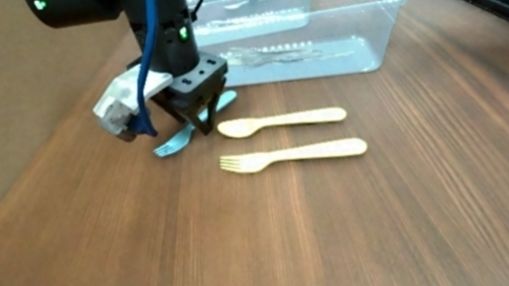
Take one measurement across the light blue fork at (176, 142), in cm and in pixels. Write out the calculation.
Physical size ≈ 5.4 cm
Edges: (160, 155), (192, 130)
Apparent size = sqrt((192 - 160)^2 + (155 - 130)^2) = 41 px
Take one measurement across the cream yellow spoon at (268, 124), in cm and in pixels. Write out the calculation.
Physical size ≈ 15.5 cm
Edges: (219, 130), (345, 115)
Apparent size = sqrt((345 - 219)^2 + (130 - 115)^2) = 127 px
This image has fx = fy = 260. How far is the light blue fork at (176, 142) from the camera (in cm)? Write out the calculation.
Depth = focal length * physical size / apparent size = 260 * 5.4 / 41 = 34.2 cm
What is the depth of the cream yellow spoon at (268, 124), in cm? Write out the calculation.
Depth = focal length * physical size / apparent size = 260 * 15.5 / 127 = 31.7 cm
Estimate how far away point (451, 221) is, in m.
0.21
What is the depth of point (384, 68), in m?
0.37
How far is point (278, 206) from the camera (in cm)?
25.3
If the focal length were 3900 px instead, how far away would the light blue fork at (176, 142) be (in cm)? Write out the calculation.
Depth = focal length * physical size / apparent size = 3900 * 5.4 / 41 = 513.7 cm
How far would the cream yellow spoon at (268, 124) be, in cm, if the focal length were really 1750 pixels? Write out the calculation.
Depth = focal length * physical size / apparent size = 1750 * 15.5 / 127 = 213.6 cm
